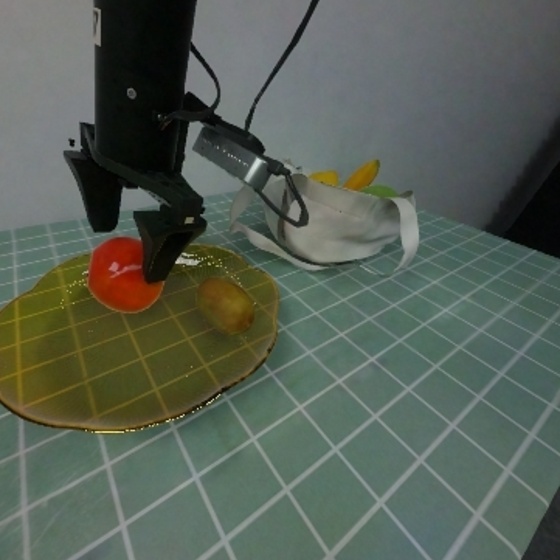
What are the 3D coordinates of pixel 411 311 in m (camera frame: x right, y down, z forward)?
(0.151, 0.046, 0.342)

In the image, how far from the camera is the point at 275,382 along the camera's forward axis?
0.228 meters

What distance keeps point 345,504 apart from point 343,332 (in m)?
0.159

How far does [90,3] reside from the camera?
357mm

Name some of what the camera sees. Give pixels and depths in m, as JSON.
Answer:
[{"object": "red fruit", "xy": [123, 261], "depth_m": 0.225}, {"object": "brown kiwi fruit", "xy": [222, 298], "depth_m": 0.236}]

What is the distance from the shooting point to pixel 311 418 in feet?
0.675

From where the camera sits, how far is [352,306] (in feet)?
1.095

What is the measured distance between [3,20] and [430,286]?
61.2 cm

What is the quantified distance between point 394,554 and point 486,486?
8.6 centimetres

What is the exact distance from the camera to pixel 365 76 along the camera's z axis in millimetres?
733

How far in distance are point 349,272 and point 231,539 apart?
0.327 metres

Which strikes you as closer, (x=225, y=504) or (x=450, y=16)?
(x=225, y=504)

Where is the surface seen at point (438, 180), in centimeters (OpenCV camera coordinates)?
(63.9, -38.2, 129.7)

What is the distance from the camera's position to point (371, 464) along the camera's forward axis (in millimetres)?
185

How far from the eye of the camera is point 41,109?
0.357 meters

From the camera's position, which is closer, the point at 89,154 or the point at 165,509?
the point at 165,509

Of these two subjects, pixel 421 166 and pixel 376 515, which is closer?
pixel 376 515

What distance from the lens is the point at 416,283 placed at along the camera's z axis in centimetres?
39.5
